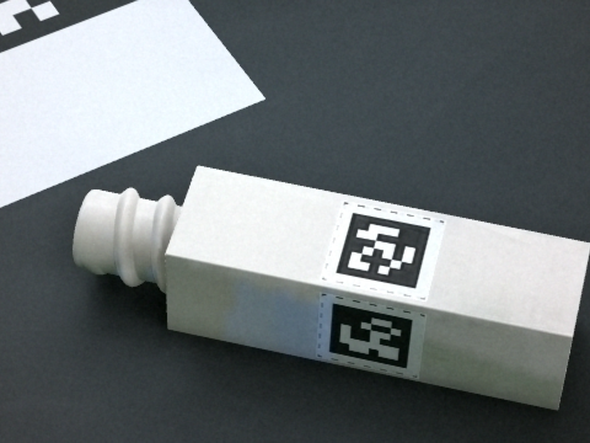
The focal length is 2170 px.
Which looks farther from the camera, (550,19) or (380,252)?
(550,19)

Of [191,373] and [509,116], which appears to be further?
[509,116]

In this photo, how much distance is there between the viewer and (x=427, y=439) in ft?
1.727

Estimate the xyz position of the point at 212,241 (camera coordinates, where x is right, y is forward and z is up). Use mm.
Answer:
(-20, 525, -5)

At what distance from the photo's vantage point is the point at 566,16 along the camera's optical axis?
2.043 ft

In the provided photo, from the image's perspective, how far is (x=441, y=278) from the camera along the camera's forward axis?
1.705ft

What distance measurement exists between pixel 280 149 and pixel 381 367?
0.261ft

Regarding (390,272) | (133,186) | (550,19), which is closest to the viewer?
(390,272)

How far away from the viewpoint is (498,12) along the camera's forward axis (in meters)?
0.623

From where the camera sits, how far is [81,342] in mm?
543

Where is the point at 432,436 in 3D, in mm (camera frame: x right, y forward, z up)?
(33, 527, -52)

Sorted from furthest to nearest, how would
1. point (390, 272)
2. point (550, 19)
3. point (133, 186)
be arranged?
point (550, 19) > point (133, 186) > point (390, 272)

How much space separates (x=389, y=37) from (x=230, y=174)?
3.78 inches

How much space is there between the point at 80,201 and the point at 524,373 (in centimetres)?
13.0

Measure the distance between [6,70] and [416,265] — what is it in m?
0.146

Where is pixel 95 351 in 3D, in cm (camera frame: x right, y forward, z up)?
(-5.0, 54.1, -3.2)

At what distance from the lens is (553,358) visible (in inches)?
20.35

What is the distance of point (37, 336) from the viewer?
0.544m

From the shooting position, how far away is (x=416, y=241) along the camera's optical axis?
527 mm

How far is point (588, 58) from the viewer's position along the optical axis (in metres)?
0.612

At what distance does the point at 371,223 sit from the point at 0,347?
0.322 ft

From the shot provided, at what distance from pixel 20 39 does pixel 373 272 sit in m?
0.147
